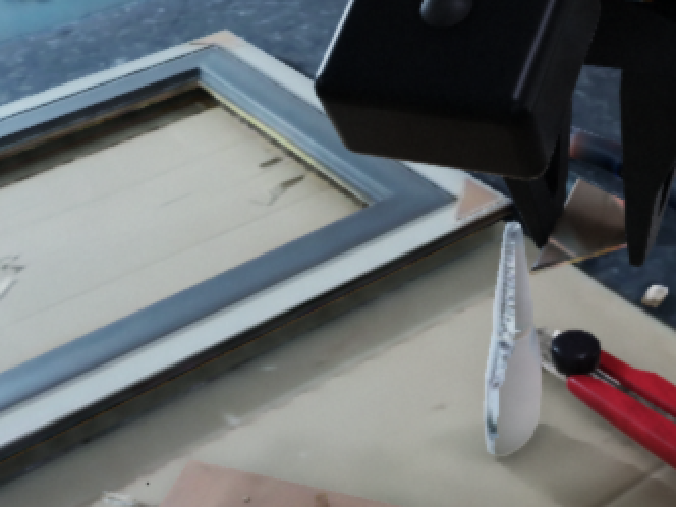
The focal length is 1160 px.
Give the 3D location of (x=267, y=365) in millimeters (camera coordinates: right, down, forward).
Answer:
(-31, 50, 526)

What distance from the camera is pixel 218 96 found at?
0.72 metres

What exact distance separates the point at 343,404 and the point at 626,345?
0.13 m

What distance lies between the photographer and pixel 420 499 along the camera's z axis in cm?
44.8

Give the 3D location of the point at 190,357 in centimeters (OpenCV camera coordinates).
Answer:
(-6.3, 4.5, 50.2)

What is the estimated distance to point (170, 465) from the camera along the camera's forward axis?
480 mm

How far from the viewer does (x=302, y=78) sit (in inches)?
28.06

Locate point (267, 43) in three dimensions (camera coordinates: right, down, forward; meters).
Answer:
(-0.049, -0.148, 0.827)

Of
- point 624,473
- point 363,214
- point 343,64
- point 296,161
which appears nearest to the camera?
point 343,64

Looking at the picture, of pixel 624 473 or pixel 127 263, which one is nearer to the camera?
pixel 624 473

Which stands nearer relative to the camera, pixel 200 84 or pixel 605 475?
pixel 605 475

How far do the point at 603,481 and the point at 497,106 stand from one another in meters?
0.28

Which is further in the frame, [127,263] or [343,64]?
[127,263]

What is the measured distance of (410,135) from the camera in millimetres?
210

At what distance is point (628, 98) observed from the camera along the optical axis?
26.7cm

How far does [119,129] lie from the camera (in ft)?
2.40

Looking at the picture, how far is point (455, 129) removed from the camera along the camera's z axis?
0.20 meters

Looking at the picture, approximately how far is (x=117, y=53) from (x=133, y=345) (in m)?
0.38

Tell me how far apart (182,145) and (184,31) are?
182mm

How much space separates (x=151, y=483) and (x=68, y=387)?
0.06 meters

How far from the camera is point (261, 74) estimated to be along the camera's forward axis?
2.375 feet

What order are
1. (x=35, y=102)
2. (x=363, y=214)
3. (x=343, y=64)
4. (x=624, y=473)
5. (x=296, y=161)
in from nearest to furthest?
(x=343, y=64)
(x=624, y=473)
(x=363, y=214)
(x=296, y=161)
(x=35, y=102)

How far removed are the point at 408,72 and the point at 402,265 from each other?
0.35 m
